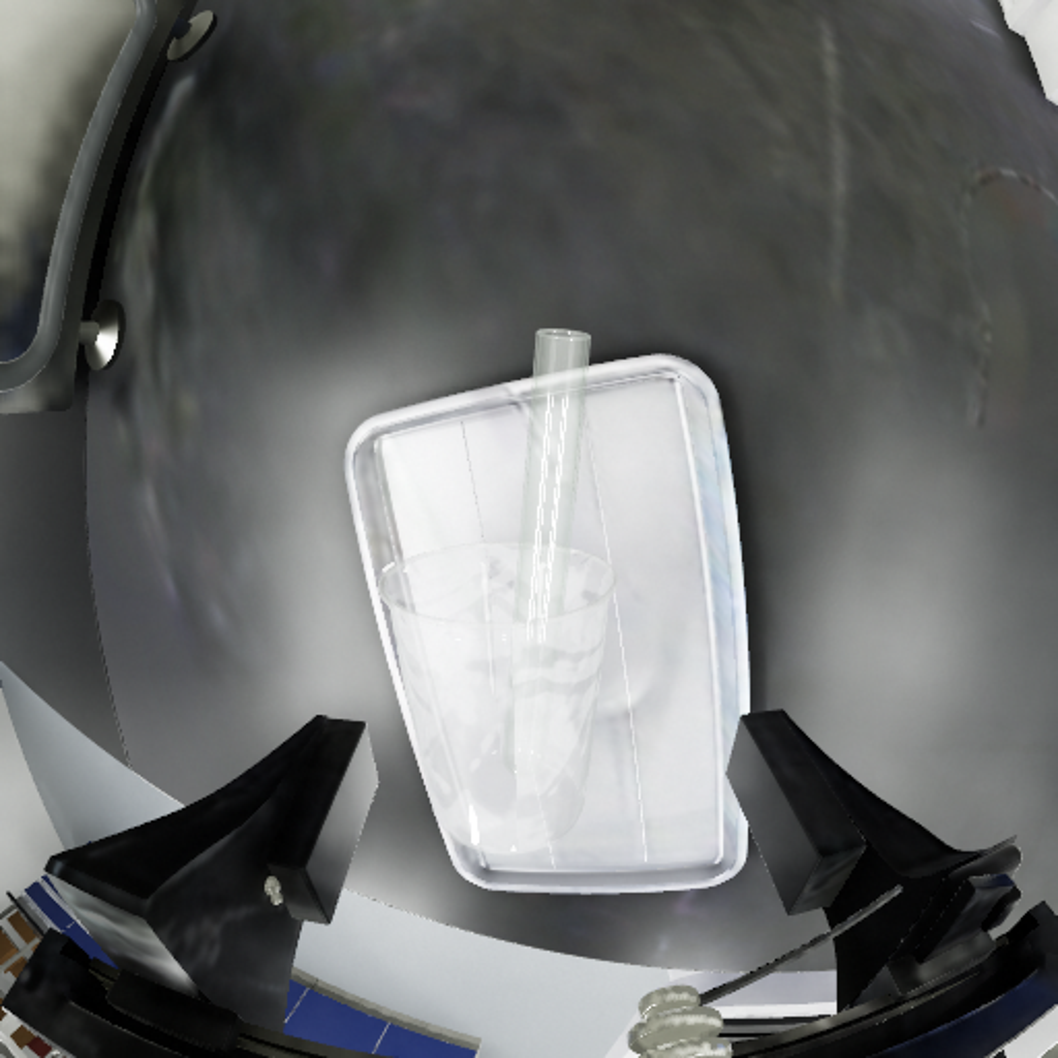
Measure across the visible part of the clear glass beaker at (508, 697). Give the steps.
Actual size ~ 6.3 cm
Opposite edges: (405, 686), (596, 708)
Size in the image = sqrt((596 - 405)**2 + (708 - 686)**2) = 192 px
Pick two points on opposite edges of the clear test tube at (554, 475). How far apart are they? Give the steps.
Actual size ~ 1.8 cm
Opposite edges: (525, 473), (578, 477)
Size in the image = sqrt((578 - 525)**2 + (477 - 473)**2) = 53 px
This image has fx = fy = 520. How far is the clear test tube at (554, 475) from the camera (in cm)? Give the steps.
Depth = focal length * actual size / size in the image = 520 * 1.8 / 53 = 17.7 cm
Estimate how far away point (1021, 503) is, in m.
0.154
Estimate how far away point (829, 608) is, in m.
0.184
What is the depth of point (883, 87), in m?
0.133
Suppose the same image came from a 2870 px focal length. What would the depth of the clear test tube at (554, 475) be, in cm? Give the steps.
Depth = focal length * actual size / size in the image = 2870 * 1.8 / 53 = 97.5 cm
